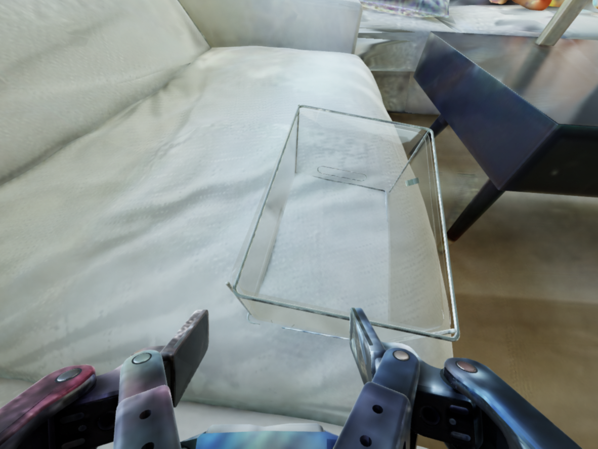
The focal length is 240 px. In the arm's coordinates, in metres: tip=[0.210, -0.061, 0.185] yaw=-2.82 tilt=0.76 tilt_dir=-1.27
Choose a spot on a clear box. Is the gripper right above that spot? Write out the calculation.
Clear box: pixel (293, 268)
Where the gripper would land: (283, 360)
Error right in the picture ≈ 0.007 m
Error up in the picture ≈ 0.028 m
Picture right, in the arm's axes = (cos(yaw), sin(yaw)) = (cos(-2.82), sin(-2.82)) = (-0.949, -0.316)
Picture up, in the arm's axes = (-sin(yaw), cos(yaw)) = (0.316, -0.949)
Move = error right · picture right + error up · picture up = 0.007 · (-0.949, -0.316) + 0.028 · (0.316, -0.949) = (0.002, -0.029) m
New position = tip + move = (0.210, -0.061) + (0.002, -0.029) = (0.212, -0.090) m
Length of the move = √(0.002² + (-0.029)²) = 0.029 m
Lined up (within 0.02 m)? 0.029 ≥ 0.02, so no
